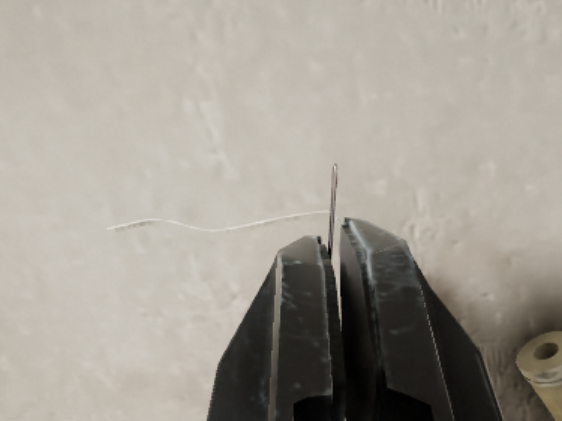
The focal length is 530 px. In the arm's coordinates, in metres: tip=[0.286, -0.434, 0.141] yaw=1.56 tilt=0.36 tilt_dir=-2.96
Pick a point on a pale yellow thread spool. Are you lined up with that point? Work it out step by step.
Pale yellow thread spool: pixel (550, 360)
Spot straight below the gripper: (332, 207)
Error right in the image: about 0.063 m
Error up in the image: about -0.040 m
Image right, in the arm's axes = (cos(yaw), sin(yaw)) = (cos(1.56), sin(1.56)) = (0.011, 1.000)
Image up, in the arm's axes = (-sin(yaw), cos(yaw)) = (-1.000, 0.011)
Move = error right * image right + error up * image up = 0.063 * (0.011, 1.000) + (-0.040) * (-1.000, 0.011) = (0.041, 0.063) m
New position = tip + move = (0.286, -0.434) + (0.041, 0.063) = (0.327, -0.371) m
Length of the move = sqrt(0.041^2 + 0.063^2) = 0.075 m
Lined up (within 0.02 m)? 0.075 >= 0.02, so no
